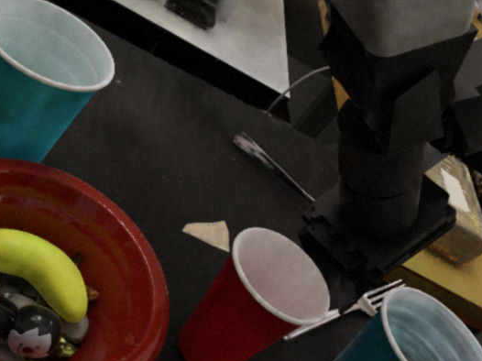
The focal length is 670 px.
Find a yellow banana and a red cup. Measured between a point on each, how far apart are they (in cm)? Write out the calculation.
Yellow banana: pixel (49, 280), depth ≈ 41.7 cm
Red cup: pixel (246, 316), depth ≈ 42.5 cm
Gap in the image plane ≈ 12.6 cm
Depth gap = 42.5 − 41.7 = 0.8 cm
Distance = √(gap in the image plane² + depth gap²) = √(12.6² + 0.8²) = 12.6 cm
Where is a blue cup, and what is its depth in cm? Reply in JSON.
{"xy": [27, 106], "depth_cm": 43.1}
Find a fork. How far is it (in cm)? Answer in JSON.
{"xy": [245, 140], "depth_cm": 71.6}
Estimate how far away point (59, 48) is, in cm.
49.1
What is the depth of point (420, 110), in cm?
36.5
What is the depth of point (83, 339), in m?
0.440
